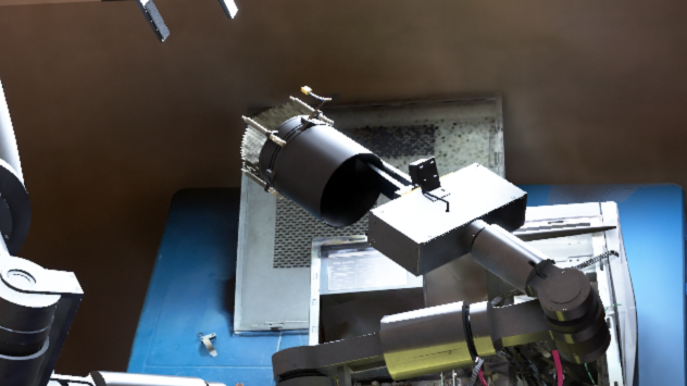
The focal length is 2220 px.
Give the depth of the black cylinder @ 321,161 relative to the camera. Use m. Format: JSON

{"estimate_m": 2.49}

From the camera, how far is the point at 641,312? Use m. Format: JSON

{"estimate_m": 2.95}

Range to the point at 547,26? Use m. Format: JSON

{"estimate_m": 3.04}

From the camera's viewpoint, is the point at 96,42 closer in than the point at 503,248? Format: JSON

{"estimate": false}

